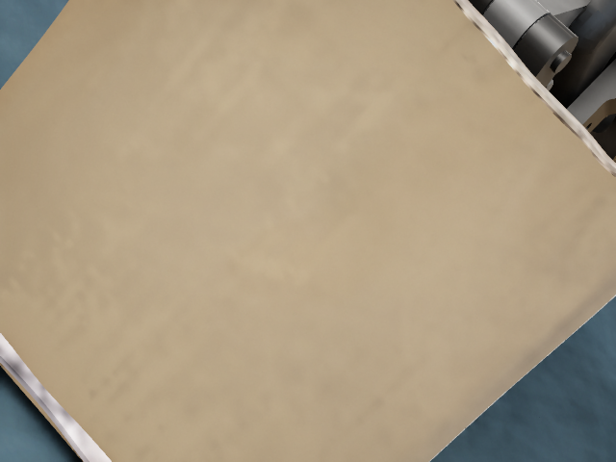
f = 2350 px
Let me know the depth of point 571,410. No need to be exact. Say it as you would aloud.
Sixty-nine centimetres

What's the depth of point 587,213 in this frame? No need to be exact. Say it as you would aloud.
Forty-six centimetres

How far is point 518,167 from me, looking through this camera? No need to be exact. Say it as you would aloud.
Forty-six centimetres

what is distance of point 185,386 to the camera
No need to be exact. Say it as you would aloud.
Fifty-two centimetres

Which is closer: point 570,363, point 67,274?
Point 67,274

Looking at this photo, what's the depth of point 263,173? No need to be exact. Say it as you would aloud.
Fifty centimetres

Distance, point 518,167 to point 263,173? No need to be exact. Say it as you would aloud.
Six centimetres

